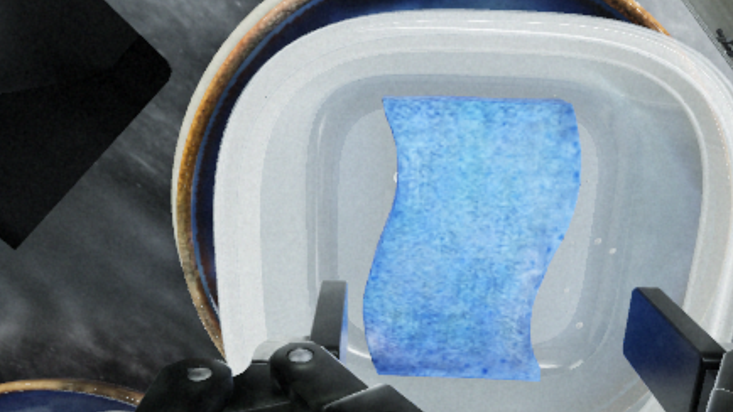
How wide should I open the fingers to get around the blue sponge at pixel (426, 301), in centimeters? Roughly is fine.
7 centimeters or so.

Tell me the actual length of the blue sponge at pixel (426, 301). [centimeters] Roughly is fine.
I make the blue sponge at pixel (426, 301) about 11 centimeters.

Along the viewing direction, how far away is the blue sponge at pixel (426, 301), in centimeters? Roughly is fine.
It's roughly 23 centimeters from the lens.

